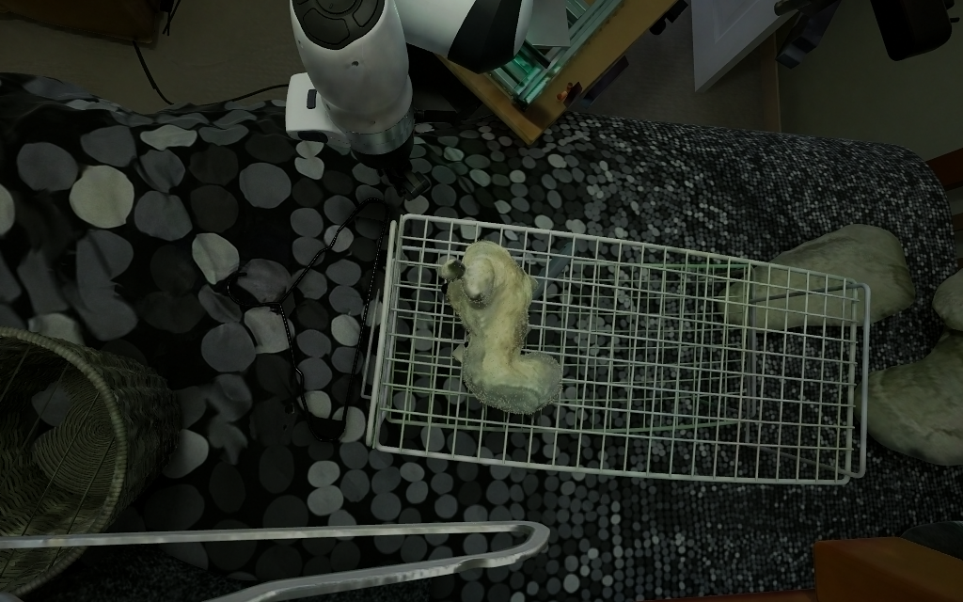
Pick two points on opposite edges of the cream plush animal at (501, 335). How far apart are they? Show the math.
Physical size: about 16.9 cm
Opposite edges: (474, 242), (525, 413)
Apparent size = sqrt((525 - 474)^2 + (413 - 242)^2) = 178 px
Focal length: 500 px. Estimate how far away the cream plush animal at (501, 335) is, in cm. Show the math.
Depth = focal length * physical size / apparent size = 500 * 16.9 / 178 = 47.5 cm
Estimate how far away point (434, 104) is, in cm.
54.1
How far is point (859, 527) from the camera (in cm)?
97.1
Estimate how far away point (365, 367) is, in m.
0.850
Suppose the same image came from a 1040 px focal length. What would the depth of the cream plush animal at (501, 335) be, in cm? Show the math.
Depth = focal length * physical size / apparent size = 1040 * 16.9 / 178 = 98.7 cm
